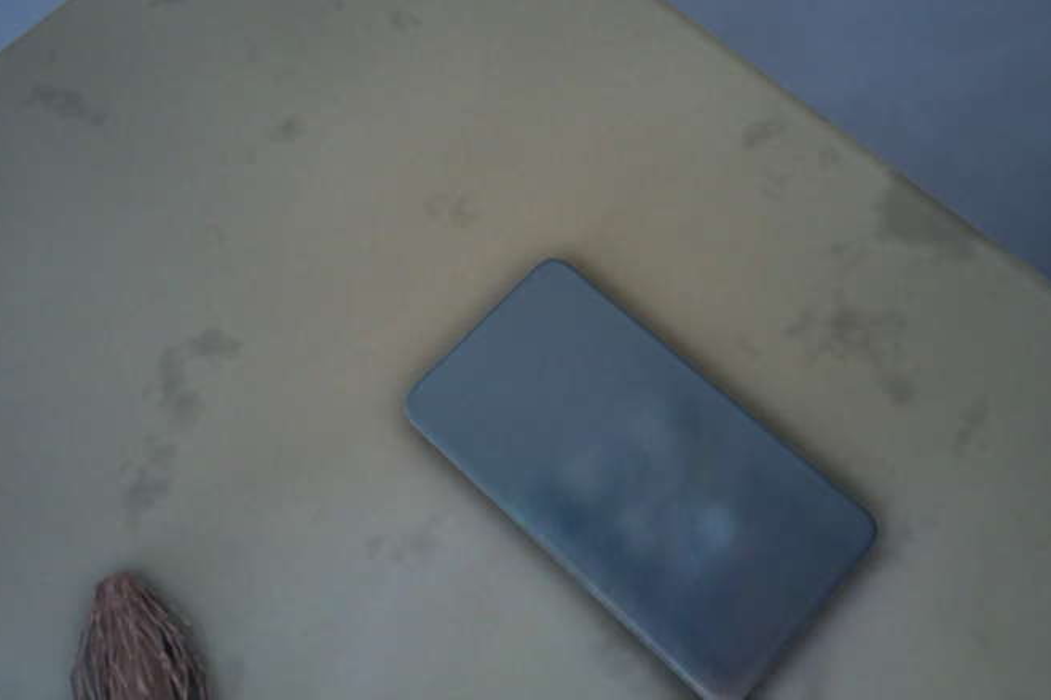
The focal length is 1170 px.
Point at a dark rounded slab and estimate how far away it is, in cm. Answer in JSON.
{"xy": [710, 552], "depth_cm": 39.6}
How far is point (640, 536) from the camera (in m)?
0.400
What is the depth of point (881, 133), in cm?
97.1
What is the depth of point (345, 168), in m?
0.478
